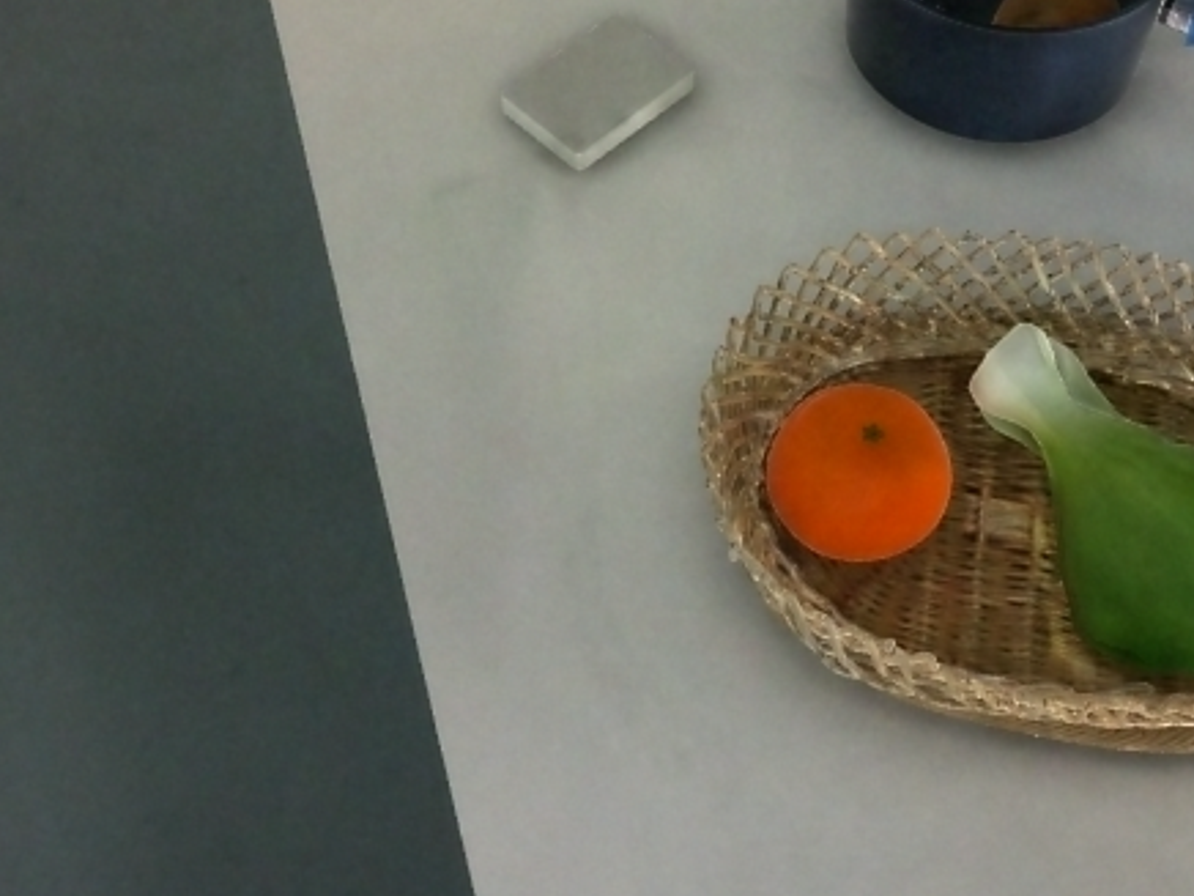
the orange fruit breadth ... 0.076 metres
